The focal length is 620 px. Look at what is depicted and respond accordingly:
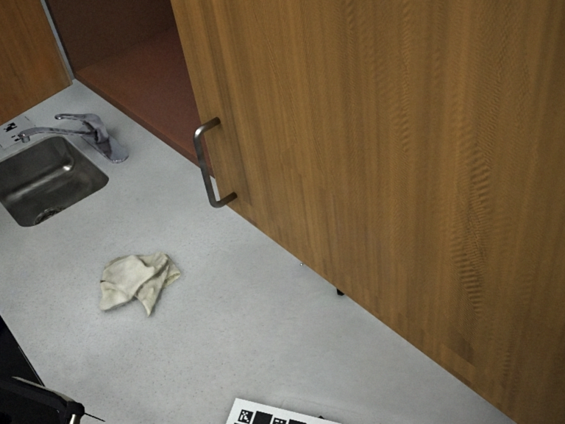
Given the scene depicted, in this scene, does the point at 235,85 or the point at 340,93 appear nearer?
the point at 340,93

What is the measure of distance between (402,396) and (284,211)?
59.0cm

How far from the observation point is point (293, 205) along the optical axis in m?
0.608

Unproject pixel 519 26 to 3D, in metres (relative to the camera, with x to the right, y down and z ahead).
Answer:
(0.118, -0.093, 0.314)

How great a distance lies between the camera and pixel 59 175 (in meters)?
1.954

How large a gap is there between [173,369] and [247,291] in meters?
0.228

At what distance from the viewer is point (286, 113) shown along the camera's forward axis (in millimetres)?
529

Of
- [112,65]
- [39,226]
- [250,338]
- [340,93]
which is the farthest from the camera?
[39,226]

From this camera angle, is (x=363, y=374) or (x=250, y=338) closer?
(x=363, y=374)

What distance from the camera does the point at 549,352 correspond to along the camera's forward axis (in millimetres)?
426

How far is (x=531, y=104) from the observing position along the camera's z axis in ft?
1.093

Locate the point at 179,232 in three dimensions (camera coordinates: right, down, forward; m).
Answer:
(-0.245, 0.050, 1.466)

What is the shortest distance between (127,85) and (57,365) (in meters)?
0.600

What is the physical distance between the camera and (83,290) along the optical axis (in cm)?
136.3

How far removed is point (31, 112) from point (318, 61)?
1768mm

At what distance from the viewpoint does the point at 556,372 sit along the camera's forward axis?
43.1 cm

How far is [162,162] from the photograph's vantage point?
1691mm
